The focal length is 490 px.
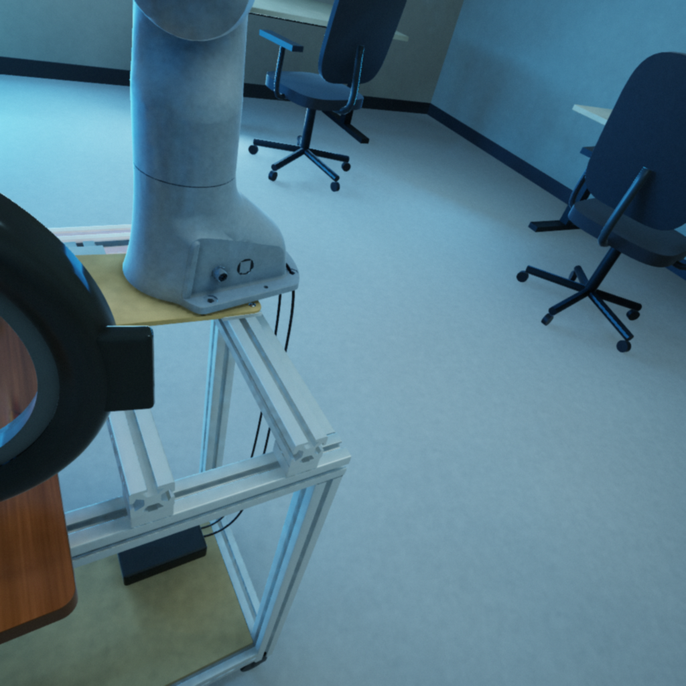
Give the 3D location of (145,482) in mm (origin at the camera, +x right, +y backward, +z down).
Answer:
(-175, -437, 124)

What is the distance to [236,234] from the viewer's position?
0.578 meters

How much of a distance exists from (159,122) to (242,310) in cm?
22.8

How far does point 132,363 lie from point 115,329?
0.022 meters

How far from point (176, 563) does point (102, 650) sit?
0.584 feet

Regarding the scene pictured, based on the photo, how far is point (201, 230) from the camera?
549 mm

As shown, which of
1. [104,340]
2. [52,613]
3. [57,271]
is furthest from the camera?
[52,613]

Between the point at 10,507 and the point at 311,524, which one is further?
the point at 311,524

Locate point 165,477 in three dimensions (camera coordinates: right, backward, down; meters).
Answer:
(-0.155, -0.432, 0.118)

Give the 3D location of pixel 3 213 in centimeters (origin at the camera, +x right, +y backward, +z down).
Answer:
(-14.2, -20.7, -5.4)

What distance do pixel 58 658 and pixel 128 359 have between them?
2.830ft

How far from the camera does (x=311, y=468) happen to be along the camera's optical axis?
54.0 cm

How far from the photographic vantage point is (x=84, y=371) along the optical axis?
0.851ft

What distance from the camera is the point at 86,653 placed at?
2.800 ft

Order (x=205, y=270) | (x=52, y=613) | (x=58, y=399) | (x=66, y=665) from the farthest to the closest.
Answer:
1. (x=66, y=665)
2. (x=205, y=270)
3. (x=52, y=613)
4. (x=58, y=399)

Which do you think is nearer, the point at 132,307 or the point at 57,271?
the point at 57,271

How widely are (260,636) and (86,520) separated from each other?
0.576m

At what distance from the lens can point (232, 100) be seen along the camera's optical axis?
1.627ft

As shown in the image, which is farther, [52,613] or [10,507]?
[10,507]

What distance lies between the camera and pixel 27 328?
0.794 feet

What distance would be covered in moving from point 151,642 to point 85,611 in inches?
5.32

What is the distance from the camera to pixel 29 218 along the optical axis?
0.720 ft

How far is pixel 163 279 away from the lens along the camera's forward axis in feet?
1.884
